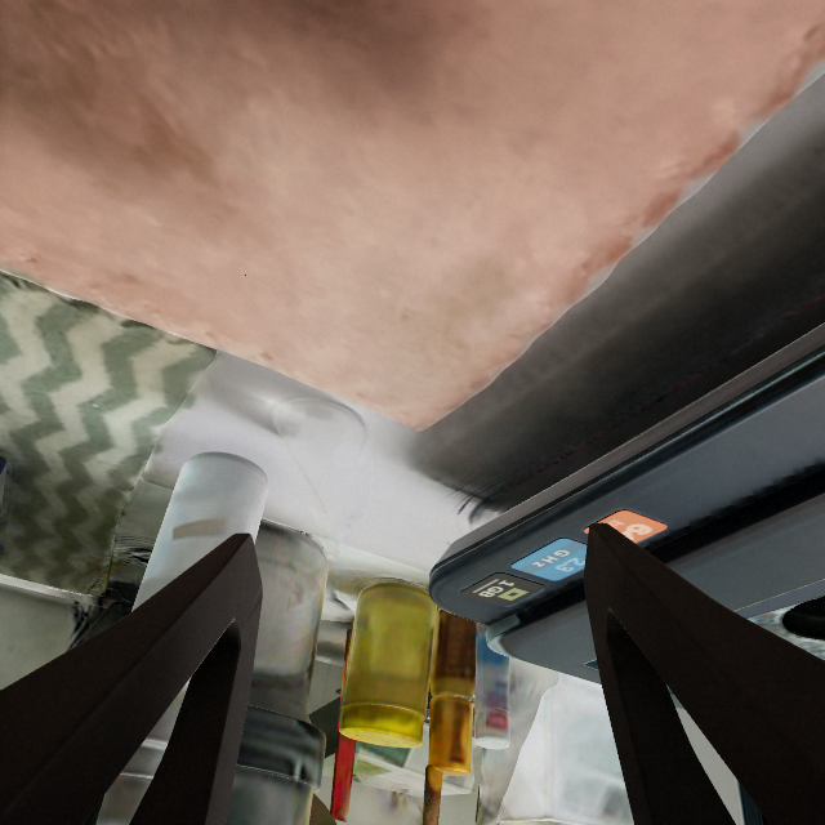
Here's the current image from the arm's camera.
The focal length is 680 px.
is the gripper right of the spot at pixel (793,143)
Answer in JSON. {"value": false}
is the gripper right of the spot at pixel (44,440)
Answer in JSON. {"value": true}
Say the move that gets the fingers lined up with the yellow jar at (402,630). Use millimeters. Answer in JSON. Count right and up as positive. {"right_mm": -6, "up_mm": -160}
